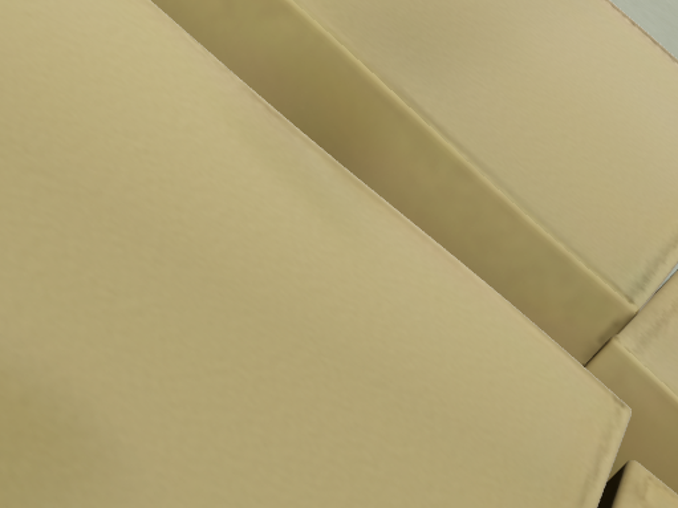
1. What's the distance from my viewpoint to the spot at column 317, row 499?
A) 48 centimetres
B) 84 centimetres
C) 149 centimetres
A
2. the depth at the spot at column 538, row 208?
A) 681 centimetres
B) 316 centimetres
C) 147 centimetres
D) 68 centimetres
D
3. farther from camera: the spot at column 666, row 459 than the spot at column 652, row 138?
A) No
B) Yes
A
